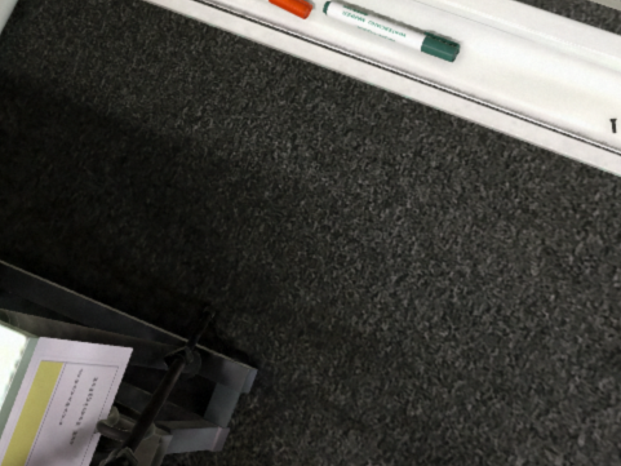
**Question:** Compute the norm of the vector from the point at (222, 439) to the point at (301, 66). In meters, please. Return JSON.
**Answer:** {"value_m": 0.63}

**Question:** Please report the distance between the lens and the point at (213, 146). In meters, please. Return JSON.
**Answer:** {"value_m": 1.77}

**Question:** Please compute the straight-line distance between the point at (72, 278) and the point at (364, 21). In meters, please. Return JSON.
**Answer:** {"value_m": 0.96}

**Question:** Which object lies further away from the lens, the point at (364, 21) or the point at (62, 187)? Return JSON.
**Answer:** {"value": "point at (62, 187)"}

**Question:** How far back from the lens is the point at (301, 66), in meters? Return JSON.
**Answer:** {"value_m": 1.75}

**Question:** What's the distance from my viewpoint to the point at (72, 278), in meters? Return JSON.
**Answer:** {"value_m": 1.80}

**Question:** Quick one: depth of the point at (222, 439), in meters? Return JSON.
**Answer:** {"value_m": 1.65}

